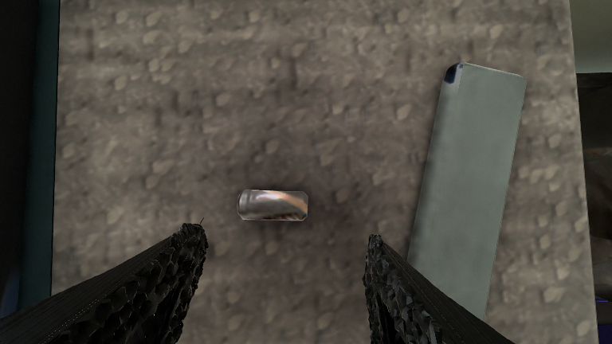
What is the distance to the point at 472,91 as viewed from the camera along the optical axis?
0.15 meters

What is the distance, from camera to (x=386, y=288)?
3.07 inches

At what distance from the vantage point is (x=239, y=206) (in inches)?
5.44

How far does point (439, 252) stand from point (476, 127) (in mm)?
71

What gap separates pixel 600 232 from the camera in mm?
1031

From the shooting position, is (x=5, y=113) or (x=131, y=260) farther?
(x=5, y=113)

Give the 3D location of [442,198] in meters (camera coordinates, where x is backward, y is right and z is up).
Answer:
(-0.142, 0.073, -0.014)

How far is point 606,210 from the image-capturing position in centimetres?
100.7

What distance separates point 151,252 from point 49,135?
14.2 cm

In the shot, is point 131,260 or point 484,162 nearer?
point 131,260

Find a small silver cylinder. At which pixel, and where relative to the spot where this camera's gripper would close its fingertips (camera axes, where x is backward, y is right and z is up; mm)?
(281,202), offset (-39, -5, 11)

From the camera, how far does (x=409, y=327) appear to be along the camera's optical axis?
0.06 metres

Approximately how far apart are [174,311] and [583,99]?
5.137 ft

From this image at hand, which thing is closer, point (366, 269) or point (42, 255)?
point (366, 269)

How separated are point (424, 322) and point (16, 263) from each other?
0.676 ft

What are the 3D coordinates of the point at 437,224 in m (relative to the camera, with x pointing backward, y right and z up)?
(-0.141, 0.070, -0.028)

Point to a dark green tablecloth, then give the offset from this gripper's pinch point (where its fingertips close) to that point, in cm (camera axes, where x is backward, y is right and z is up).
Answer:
(34, 285), offset (-4.9, -14.5, -3.7)

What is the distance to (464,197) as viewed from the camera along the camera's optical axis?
5.61 inches

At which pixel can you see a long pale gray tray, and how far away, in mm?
[490,113], 146 mm

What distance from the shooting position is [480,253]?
5.55 inches
